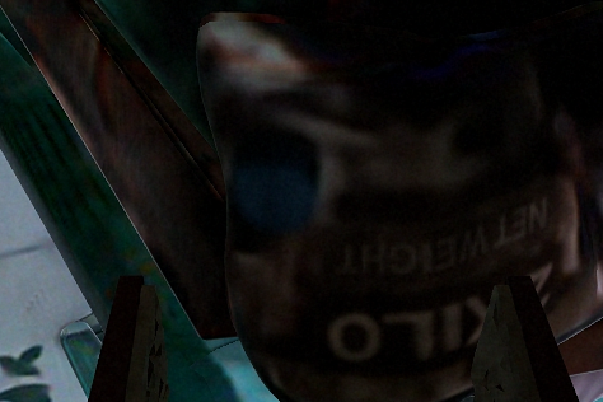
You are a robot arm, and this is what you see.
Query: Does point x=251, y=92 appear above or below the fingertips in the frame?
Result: above
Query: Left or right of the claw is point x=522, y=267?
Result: right
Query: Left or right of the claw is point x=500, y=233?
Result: right
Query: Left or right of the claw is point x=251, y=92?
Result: left
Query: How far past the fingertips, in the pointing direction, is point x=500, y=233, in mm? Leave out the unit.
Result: 33
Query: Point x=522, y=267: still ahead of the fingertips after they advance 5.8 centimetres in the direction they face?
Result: no
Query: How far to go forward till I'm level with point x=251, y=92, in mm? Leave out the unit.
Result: 38
